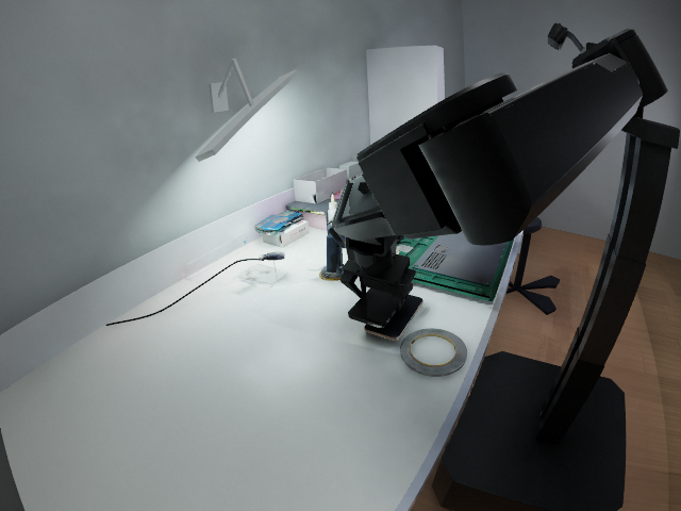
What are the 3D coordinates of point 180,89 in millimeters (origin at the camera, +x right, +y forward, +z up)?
(-390, 696, 403)

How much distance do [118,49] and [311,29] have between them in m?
0.700

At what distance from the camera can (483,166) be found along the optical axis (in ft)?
0.652

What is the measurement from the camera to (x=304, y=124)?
1.108 m

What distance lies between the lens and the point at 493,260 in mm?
774

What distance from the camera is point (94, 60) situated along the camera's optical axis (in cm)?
49.3

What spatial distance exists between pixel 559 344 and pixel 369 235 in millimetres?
1605

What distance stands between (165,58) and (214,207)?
1.376ft

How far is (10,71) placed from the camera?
34.8 centimetres

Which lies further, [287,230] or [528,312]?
[528,312]

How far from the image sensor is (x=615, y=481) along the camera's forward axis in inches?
23.81

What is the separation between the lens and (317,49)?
106.2 centimetres

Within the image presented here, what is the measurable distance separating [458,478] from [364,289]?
24.91 inches

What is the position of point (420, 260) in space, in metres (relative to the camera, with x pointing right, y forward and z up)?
(0.192, 0.798, -0.011)

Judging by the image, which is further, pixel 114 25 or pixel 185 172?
pixel 185 172

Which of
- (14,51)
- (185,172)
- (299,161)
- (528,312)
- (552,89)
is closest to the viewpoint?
(552,89)

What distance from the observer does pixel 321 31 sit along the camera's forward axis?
1053 mm
